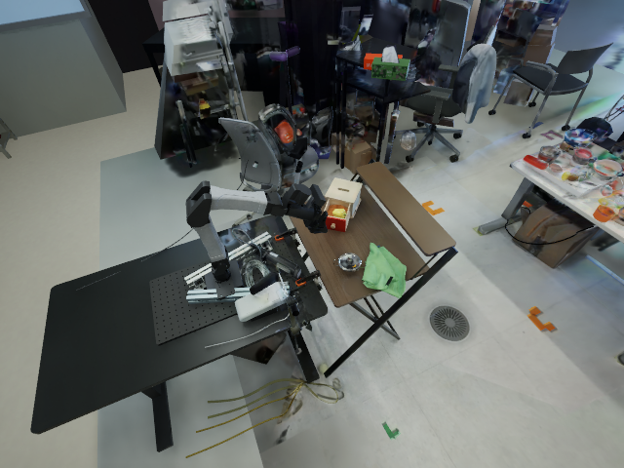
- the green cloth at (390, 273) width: 0.17 m.
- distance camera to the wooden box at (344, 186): 1.60 m.
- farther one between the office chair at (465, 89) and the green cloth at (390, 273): The office chair.
